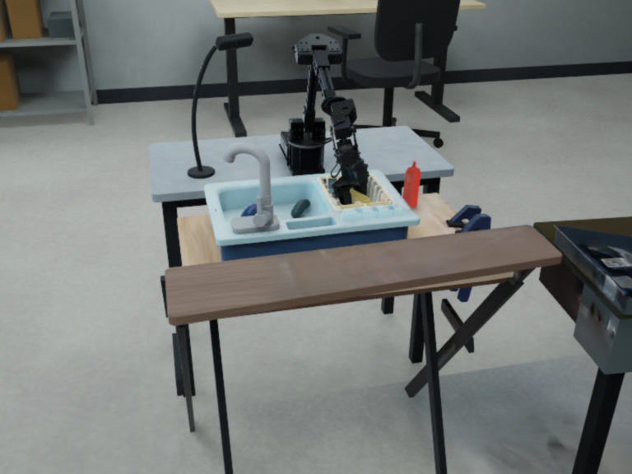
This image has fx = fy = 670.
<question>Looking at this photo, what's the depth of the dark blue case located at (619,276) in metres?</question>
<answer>1.35 m</answer>
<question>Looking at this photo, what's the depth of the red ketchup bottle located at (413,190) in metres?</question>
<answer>1.50 m</answer>
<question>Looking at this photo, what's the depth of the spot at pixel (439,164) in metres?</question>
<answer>1.82 m</answer>
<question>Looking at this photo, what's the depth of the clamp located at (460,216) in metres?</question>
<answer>1.43 m</answer>
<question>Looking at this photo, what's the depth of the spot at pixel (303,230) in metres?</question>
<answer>1.23 m</answer>
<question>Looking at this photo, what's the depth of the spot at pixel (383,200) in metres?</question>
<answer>1.37 m</answer>
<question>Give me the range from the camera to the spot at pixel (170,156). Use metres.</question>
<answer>1.86 m</answer>
